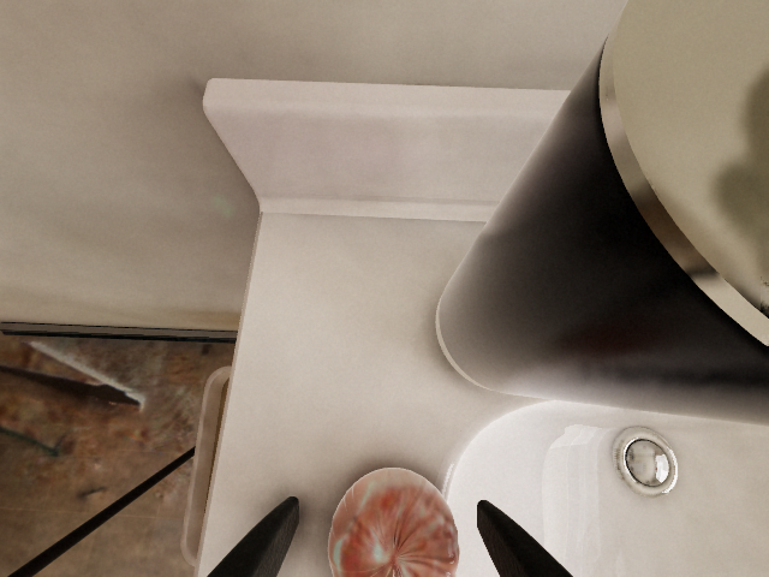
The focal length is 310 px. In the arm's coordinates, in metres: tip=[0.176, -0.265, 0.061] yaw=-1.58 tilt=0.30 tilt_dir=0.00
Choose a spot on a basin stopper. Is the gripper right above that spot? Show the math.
Basin stopper: at (655, 468)
Spot straight below the gripper: (392, 511)
Gap right in the picture: about 0.219 m
Gap up in the picture: about -0.016 m (as if seen from straight overhead; perspective puts the point's pixel above the landing spot)
Picture right, in the arm's axes = (cos(yaw), sin(yaw)) = (cos(-1.58), sin(-1.58)) = (-0.009, -1.000)
Picture up, in the arm's axes = (-sin(yaw), cos(yaw)) = (1.000, -0.009)
Move = gap right * picture right + gap up * picture up = 0.219 * (-0.009, -1.000) + (-0.016) * (1.000, -0.009) = (-0.018, -0.219) m
Goal = tip + move = (0.176, -0.265) + (-0.018, -0.219) = (0.158, -0.484) m
Length of the move = sqrt((-0.018)^2 + (-0.219)^2) = 0.220 m
Lined up (within 0.02 m)? 0.220 >= 0.02, so no
